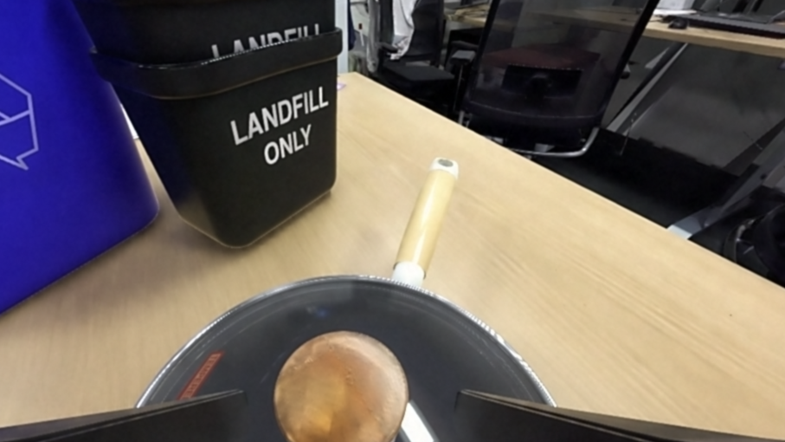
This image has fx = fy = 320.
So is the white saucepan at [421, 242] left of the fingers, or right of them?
Right
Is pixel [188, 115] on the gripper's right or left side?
Left
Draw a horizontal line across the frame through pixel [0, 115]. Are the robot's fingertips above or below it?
Below
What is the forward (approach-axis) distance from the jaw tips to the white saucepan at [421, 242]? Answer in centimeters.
Approximately 12.6 cm
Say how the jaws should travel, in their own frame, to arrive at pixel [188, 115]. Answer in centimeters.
11.3 cm left, 7.5 cm up and 17.3 cm forward
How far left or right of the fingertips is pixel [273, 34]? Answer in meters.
0.059 m left
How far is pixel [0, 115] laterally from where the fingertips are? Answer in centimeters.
24.0 cm left
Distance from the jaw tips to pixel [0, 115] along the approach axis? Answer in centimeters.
Approximately 17.2 cm
